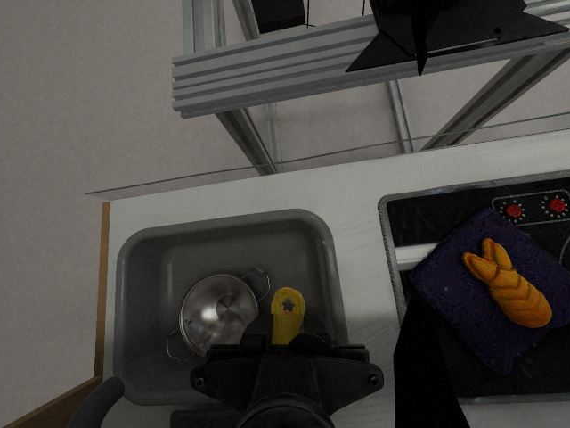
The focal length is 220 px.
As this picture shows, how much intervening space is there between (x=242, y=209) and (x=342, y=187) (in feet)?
0.371

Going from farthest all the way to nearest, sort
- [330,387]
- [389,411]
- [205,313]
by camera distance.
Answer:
[205,313] → [389,411] → [330,387]

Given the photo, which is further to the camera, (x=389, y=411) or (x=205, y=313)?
(x=205, y=313)

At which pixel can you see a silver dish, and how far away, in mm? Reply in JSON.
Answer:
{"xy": [221, 317], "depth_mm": 283}

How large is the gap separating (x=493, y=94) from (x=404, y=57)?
0.310 metres

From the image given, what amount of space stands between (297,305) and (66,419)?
0.238 meters

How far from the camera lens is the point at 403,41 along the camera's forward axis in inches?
7.55

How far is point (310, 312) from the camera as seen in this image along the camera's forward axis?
0.885 feet

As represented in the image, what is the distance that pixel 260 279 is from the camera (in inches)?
11.25

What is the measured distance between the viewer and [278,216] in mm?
234

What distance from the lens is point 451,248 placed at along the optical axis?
0.647 feet

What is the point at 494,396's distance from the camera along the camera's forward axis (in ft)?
0.596

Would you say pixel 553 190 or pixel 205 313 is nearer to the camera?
pixel 553 190

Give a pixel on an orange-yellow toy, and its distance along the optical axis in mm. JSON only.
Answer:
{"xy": [494, 267], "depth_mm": 177}

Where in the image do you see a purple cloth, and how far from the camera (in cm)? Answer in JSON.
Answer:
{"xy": [435, 280], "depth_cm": 19.4}

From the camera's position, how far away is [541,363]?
18.1 centimetres

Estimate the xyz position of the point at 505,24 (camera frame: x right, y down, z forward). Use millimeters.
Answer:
(185, -158, 181)

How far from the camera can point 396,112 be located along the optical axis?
748 millimetres

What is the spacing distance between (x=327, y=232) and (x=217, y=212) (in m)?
0.125

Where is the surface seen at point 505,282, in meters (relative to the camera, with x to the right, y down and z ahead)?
(0.178, 0.055, 0.173)
